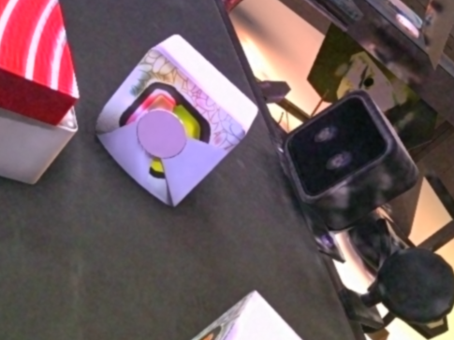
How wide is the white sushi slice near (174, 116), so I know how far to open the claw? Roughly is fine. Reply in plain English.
To grasp the white sushi slice near (174, 116), the gripper must open about 4 centimeters.
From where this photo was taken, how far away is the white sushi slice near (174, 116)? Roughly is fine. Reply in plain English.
The range from the camera to the white sushi slice near (174, 116) is 17 centimeters.
